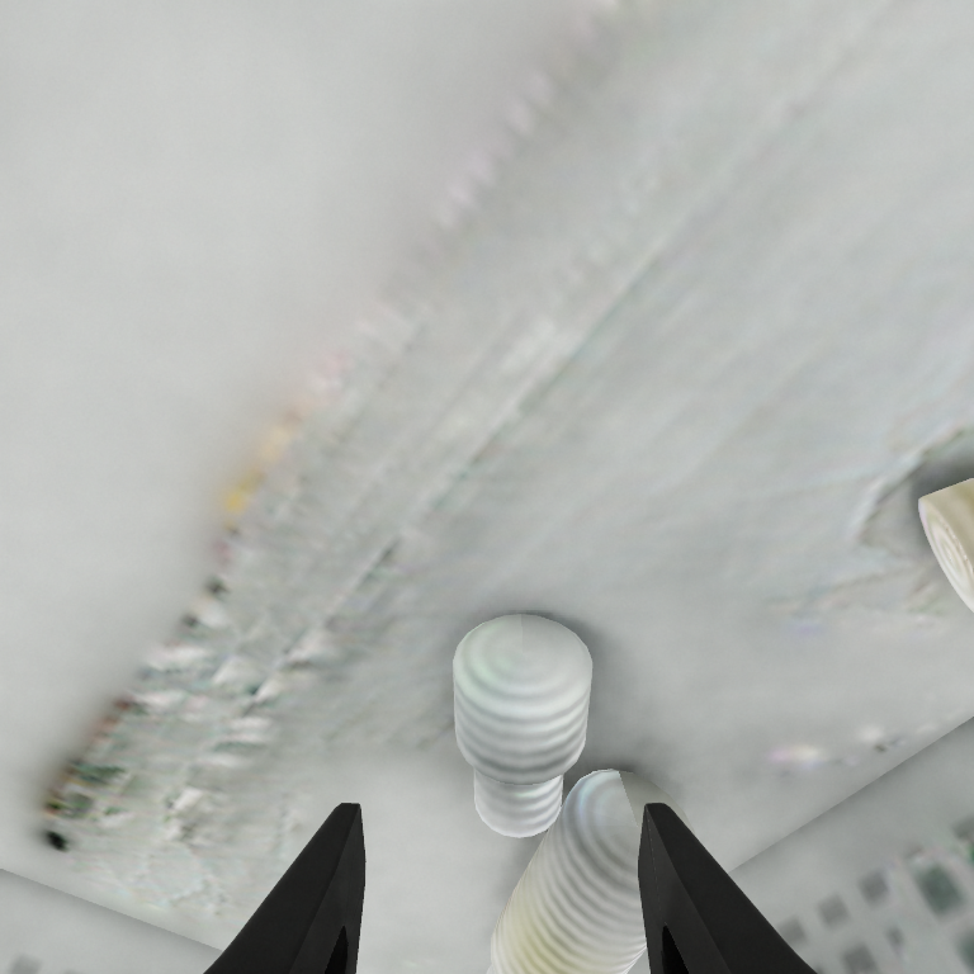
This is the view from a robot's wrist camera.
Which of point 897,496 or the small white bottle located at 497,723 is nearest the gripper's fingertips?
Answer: The small white bottle located at 497,723
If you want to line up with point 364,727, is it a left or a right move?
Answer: Left
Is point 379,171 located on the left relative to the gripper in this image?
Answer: Yes
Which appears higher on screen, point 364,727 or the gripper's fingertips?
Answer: Point 364,727
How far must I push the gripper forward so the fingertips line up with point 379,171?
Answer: Approx. 29mm
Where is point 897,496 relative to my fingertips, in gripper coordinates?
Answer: Right by 66mm, up by 37mm, forward by 34mm
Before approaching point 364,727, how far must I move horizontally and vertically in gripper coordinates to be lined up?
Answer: Left by 28mm, down by 20mm
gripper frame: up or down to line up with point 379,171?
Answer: Up
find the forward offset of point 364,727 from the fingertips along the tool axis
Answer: Approx. 44mm
